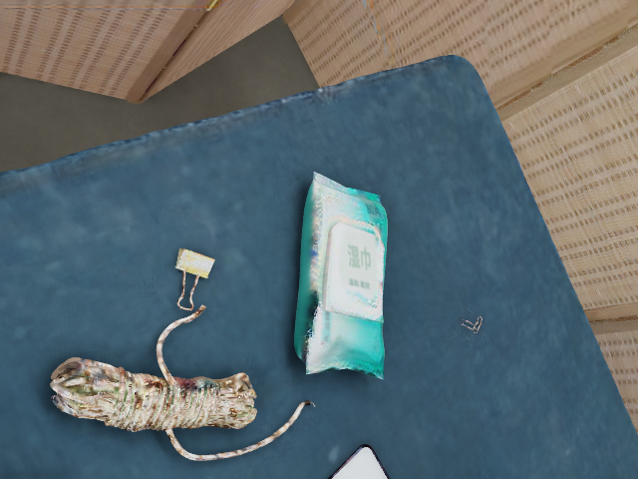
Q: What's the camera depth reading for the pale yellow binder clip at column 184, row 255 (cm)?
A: 56.0
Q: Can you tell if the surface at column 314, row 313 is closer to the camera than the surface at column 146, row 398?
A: No
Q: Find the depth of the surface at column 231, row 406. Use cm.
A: 52.3
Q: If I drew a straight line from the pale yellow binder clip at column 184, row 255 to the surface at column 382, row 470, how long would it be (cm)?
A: 30.3
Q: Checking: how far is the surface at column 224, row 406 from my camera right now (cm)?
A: 51.8
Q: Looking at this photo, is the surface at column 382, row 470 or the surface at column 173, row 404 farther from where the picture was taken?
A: surface at column 382, row 470
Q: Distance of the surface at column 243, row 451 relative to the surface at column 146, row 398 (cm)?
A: 12.0
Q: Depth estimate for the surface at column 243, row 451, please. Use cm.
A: 55.3
